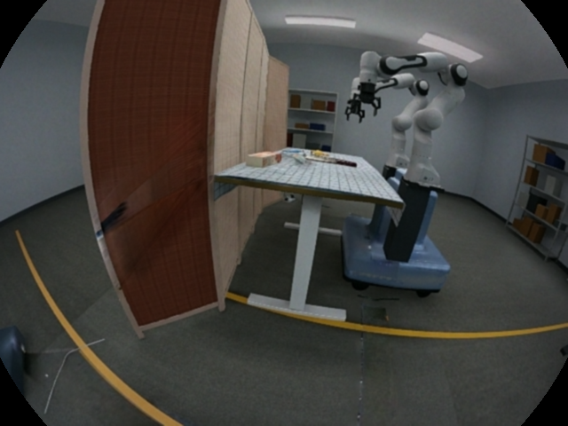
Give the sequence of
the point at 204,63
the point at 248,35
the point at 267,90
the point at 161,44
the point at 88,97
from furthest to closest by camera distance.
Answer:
1. the point at 267,90
2. the point at 248,35
3. the point at 204,63
4. the point at 161,44
5. the point at 88,97

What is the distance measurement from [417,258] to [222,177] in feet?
3.87

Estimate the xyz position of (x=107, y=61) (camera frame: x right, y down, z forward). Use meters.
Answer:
(-0.568, -0.488, 0.422)

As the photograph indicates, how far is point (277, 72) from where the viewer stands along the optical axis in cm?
200.0

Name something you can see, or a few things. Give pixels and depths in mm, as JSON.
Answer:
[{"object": "folding paper fan", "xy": [335, 161], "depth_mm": 1316}, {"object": "orange snack box", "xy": [272, 159], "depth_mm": 1046}]

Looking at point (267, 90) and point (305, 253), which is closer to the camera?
point (305, 253)

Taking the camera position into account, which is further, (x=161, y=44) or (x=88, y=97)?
(x=161, y=44)

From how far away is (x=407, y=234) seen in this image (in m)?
1.05

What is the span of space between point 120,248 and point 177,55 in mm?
740

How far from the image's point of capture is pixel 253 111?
1448 mm

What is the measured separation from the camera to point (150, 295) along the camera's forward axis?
0.80 m

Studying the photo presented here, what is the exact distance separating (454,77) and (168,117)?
1.28 metres

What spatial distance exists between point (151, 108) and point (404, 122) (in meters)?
1.43

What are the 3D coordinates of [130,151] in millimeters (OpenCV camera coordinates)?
(-518, -209, 598)

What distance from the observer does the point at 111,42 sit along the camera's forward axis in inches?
15.60

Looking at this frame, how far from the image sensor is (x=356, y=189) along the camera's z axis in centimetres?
76.0

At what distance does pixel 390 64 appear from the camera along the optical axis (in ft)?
2.41

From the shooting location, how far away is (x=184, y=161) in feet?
2.42
